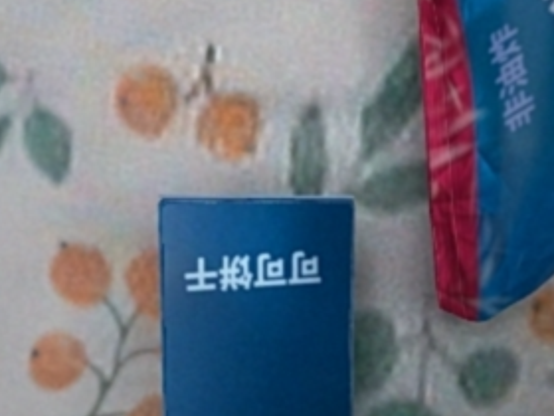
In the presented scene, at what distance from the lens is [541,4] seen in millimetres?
140

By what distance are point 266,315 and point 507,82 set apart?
3.71 inches

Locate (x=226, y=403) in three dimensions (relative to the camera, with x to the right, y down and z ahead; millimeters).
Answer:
(-13, 52, 119)

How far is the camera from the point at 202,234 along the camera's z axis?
12.3 cm

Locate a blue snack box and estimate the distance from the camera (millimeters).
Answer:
[277,393], 119 millimeters

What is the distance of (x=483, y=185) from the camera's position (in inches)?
5.70

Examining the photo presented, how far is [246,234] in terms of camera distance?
0.123 m

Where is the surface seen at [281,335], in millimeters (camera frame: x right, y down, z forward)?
(2, 35, 120)

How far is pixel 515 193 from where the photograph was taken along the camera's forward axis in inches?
5.53

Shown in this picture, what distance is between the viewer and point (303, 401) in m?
0.118

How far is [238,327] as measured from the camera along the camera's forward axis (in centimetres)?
12.1

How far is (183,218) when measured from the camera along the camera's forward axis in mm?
124
